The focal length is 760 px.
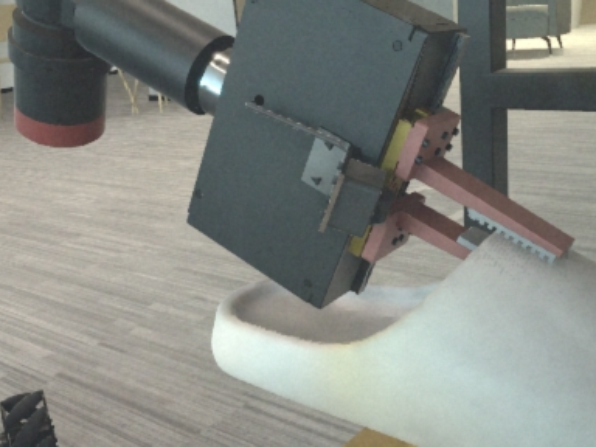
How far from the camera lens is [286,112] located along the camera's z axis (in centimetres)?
34.3

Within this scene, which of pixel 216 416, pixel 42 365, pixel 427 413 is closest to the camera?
pixel 427 413

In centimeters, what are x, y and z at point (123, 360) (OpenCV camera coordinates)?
(-37.5, 29.5, 165.1)

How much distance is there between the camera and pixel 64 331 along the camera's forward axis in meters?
1.842

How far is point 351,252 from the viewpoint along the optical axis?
1.141ft

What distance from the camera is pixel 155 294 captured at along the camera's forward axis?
2.016 metres

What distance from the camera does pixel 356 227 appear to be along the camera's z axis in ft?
1.005

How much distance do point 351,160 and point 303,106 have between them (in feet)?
0.129

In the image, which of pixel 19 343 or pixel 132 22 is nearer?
pixel 132 22

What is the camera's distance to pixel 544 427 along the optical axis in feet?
0.880

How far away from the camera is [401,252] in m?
2.125

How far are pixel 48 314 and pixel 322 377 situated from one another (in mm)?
1757

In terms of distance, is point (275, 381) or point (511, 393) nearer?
point (511, 393)

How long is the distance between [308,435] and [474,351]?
1054 mm

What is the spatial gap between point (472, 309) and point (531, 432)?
0.050m

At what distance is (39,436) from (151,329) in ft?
2.060

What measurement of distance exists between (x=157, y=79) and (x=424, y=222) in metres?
0.153

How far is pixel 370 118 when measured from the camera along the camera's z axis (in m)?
0.320

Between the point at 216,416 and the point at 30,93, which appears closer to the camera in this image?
the point at 30,93

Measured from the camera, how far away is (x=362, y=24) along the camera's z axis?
12.27 inches

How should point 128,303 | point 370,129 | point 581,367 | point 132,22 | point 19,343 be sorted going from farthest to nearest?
1. point 128,303
2. point 19,343
3. point 132,22
4. point 370,129
5. point 581,367

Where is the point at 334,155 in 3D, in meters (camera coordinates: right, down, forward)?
(0.016, -0.030, 0.332)

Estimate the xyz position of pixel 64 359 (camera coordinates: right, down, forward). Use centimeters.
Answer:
(-51.2, 29.8, 169.2)
